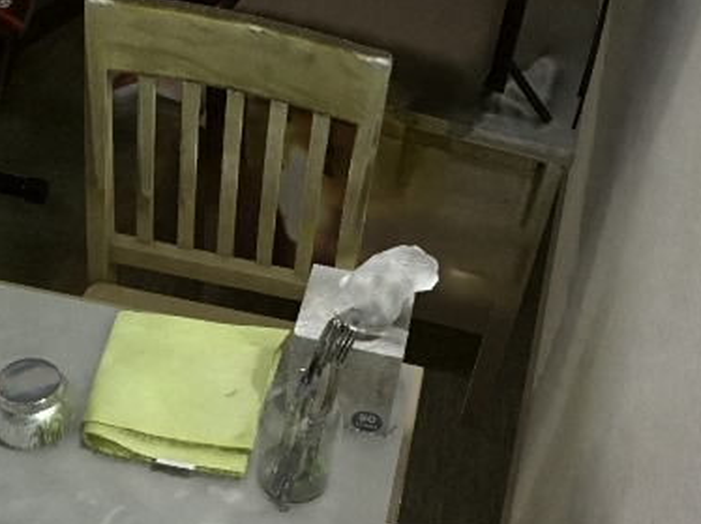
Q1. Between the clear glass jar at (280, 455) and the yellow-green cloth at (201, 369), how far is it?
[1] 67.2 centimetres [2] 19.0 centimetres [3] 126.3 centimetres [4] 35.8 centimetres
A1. [2] 19.0 centimetres

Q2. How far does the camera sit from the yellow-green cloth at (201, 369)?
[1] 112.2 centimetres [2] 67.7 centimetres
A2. [1] 112.2 centimetres

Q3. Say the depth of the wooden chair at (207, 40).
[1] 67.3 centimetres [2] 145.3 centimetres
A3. [2] 145.3 centimetres

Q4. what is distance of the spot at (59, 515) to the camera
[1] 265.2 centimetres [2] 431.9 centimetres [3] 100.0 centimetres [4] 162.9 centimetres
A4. [3] 100.0 centimetres

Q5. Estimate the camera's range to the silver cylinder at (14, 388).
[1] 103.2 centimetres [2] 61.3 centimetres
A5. [1] 103.2 centimetres

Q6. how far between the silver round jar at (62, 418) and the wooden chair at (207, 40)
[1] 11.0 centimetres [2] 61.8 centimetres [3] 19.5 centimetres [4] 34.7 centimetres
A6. [2] 61.8 centimetres

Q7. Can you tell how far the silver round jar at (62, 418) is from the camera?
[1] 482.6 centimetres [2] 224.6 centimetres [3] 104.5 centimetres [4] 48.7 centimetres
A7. [3] 104.5 centimetres

